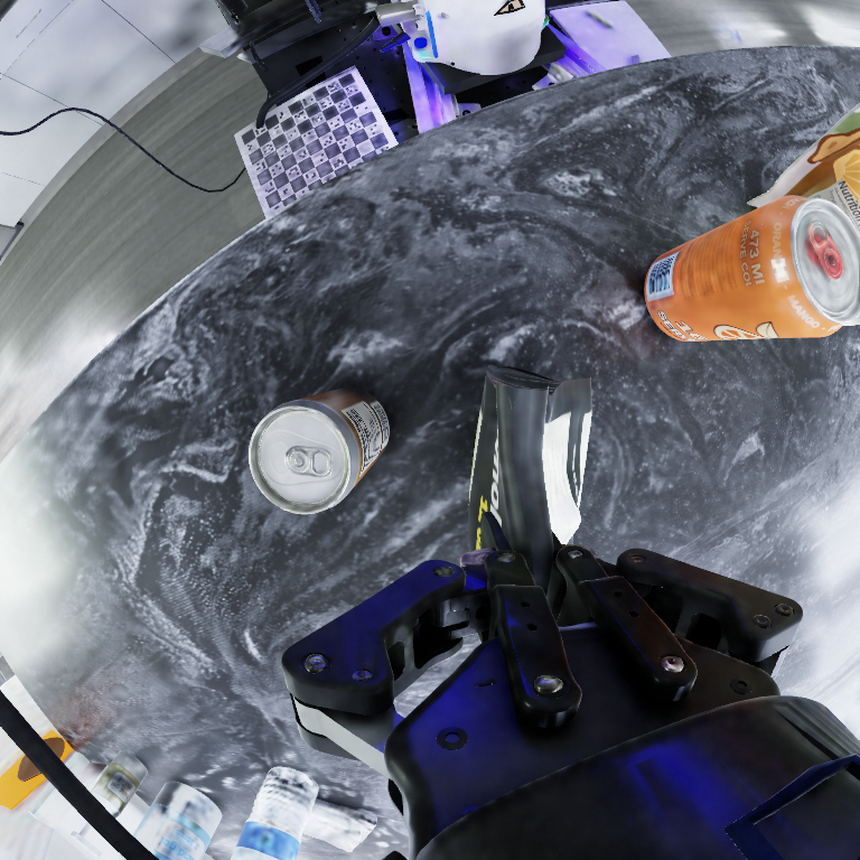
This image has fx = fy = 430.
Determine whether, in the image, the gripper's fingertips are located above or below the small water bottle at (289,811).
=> Above
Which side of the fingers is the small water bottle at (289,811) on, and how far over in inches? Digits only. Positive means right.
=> -7.3
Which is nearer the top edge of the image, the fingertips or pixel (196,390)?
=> Pixel (196,390)
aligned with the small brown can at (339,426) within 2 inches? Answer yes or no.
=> No
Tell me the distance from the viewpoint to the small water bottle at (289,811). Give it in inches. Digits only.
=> 12.6
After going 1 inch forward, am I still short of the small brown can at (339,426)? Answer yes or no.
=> Yes
